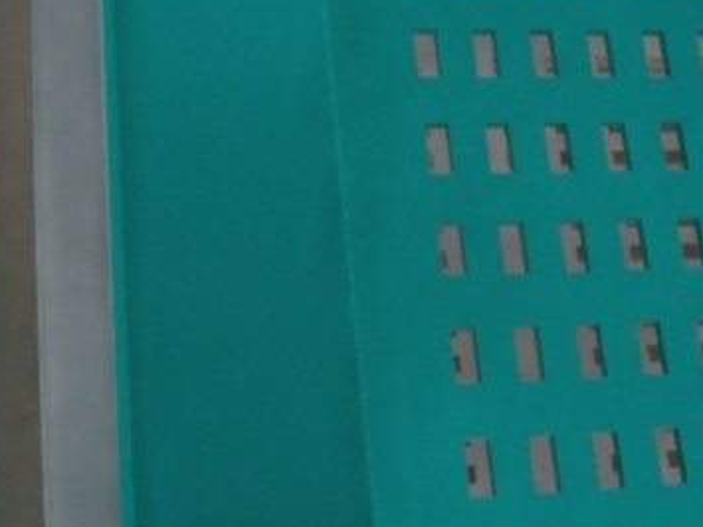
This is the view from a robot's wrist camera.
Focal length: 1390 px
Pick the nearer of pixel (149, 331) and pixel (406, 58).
pixel (149, 331)
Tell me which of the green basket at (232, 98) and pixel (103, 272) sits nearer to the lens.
green basket at (232, 98)
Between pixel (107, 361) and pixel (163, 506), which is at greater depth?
pixel (107, 361)
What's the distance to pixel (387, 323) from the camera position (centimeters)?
18.9
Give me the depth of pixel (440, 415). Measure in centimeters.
18.6
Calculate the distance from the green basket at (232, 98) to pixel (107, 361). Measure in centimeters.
16.8
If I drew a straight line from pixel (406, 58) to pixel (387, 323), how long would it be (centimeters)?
4.1
